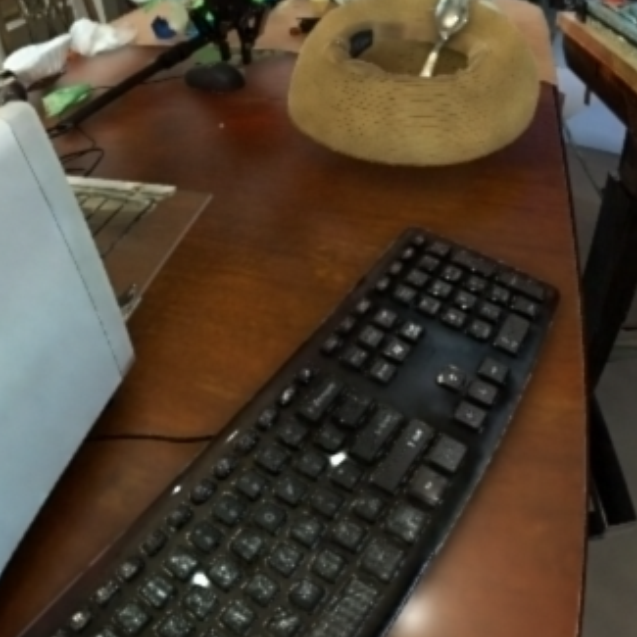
Calculate the distance from the straw hat at column 475, row 81 to the crumpled tissue at column 85, row 42.
[A] 42.0 centimeters [B] 82.7 centimeters [C] 21.3 centimeters
=> [B]
Which is nearer to us in this shot, the straw hat at column 475, row 81 or point column 396, row 367?
[A] point column 396, row 367 [B] the straw hat at column 475, row 81
=> [A]
Compare the depth of point column 263, row 636 and the crumpled tissue at column 85, row 42. Which is farther?
[A] point column 263, row 636 [B] the crumpled tissue at column 85, row 42
=> [B]
